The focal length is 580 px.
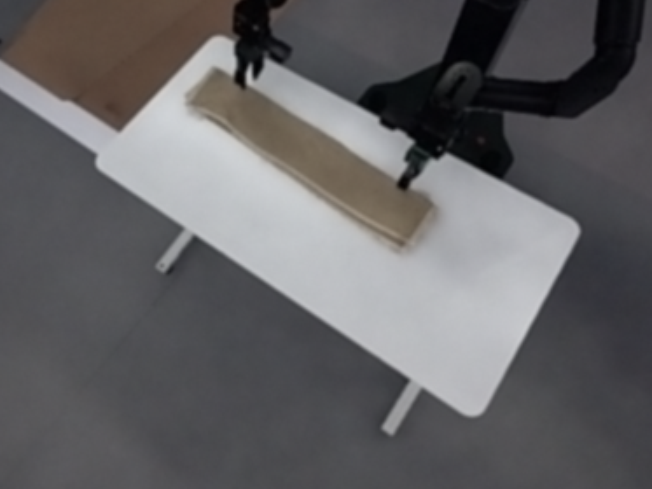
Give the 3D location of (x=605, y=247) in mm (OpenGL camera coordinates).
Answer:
(1079, -4, -2463)

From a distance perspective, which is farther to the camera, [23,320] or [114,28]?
[114,28]

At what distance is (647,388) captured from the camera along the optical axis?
226.3 cm

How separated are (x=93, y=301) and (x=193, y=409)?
588 mm

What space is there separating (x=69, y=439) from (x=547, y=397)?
1.72 m

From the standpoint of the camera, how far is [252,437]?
6.801 ft

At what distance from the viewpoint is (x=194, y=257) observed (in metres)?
2.31

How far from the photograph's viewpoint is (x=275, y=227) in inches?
60.09

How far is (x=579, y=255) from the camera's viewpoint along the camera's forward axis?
2441 mm

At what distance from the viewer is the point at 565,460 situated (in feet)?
7.04

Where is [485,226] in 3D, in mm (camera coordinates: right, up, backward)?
(404, 50, -1576)

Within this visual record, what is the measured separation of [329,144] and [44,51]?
186.2 centimetres

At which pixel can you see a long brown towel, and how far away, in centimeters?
(296, 154), 160.5 centimeters

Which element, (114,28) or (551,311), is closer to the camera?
(551,311)

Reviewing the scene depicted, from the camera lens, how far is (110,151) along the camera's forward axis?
1581 mm

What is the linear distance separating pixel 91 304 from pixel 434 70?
1.66m

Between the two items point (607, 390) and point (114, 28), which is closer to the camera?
point (607, 390)

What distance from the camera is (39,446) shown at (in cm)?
199.0
